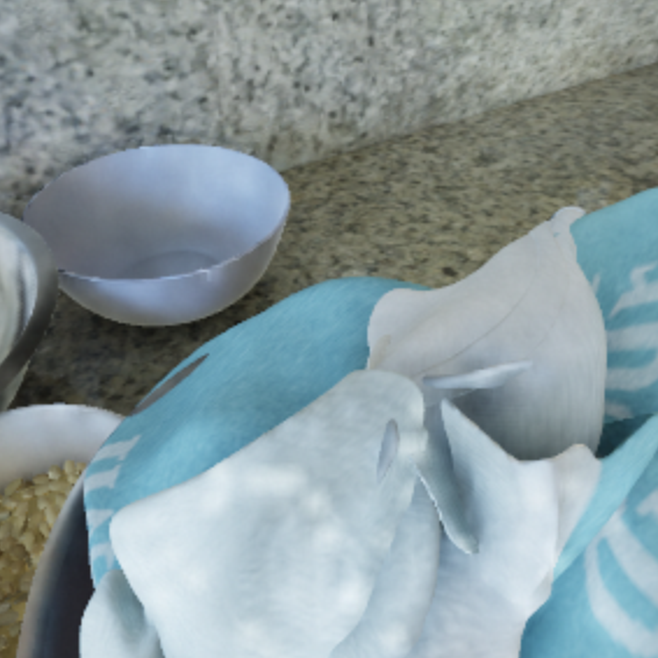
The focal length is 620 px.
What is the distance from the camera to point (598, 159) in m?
0.581

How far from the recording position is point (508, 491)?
0.108 metres

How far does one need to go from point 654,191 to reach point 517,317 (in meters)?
0.083

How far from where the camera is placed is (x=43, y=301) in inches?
11.76

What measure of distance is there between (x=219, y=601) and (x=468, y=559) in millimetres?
46

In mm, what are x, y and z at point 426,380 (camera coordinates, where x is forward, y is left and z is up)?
(119, -18, -10)

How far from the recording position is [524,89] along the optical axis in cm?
67.6

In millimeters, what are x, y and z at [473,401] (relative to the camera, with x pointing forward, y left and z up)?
(127, -29, -15)

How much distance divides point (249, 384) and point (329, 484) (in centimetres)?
5.6

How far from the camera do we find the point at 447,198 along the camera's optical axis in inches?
20.72

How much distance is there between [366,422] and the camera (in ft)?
0.352

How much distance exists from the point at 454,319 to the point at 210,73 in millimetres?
410

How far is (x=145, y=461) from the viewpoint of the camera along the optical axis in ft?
0.507

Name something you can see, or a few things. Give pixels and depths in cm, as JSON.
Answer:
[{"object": "white bowl", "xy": [212, 242], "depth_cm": 45.8}]

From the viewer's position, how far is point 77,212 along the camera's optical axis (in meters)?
0.428
